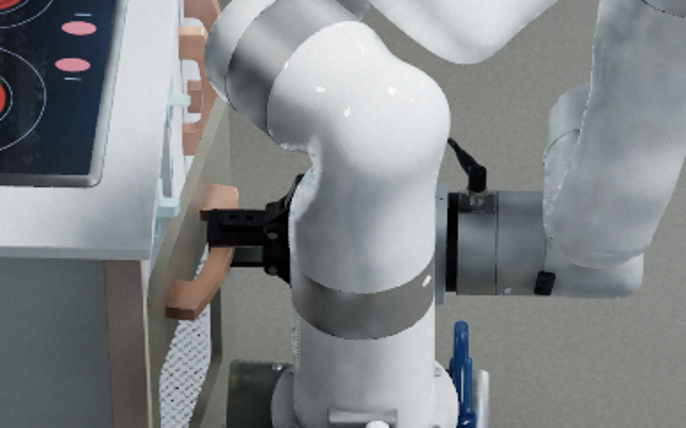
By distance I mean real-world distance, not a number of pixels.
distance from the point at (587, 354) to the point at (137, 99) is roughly 0.6 metres
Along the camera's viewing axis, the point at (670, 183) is 3.5 metres out.
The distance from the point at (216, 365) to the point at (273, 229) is 0.2 metres.
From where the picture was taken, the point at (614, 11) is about 3.5 metres away.
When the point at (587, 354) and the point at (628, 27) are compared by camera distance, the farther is the point at (587, 354).
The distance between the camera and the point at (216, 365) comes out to 3.8 metres.
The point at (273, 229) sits 3.6 metres from the camera.
